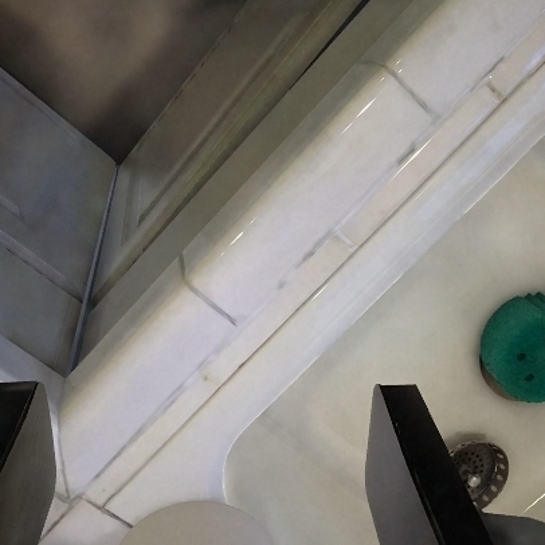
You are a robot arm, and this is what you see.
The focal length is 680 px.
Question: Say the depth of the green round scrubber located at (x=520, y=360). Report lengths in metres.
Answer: ~0.63 m

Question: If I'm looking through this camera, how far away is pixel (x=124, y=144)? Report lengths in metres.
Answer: ~1.24 m

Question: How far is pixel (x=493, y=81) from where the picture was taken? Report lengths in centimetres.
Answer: ~37 cm

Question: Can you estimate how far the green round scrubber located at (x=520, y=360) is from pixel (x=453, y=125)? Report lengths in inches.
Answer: ~13 in

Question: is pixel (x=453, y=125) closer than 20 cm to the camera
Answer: No

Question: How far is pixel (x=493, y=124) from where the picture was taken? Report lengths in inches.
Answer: ~15 in

